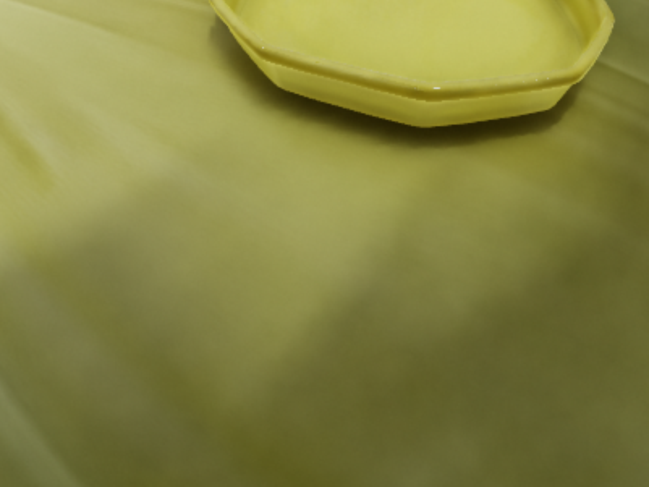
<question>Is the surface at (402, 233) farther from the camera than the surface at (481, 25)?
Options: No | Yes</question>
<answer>No</answer>
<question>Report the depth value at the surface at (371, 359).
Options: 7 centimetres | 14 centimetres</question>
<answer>7 centimetres</answer>
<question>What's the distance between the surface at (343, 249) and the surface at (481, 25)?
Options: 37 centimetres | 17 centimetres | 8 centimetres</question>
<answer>8 centimetres</answer>
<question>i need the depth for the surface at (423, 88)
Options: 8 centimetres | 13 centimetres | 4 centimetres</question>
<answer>8 centimetres</answer>
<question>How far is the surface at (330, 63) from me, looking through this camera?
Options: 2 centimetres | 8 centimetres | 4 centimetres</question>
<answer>8 centimetres</answer>
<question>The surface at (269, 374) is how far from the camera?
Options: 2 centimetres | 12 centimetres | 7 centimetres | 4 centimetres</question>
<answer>7 centimetres</answer>
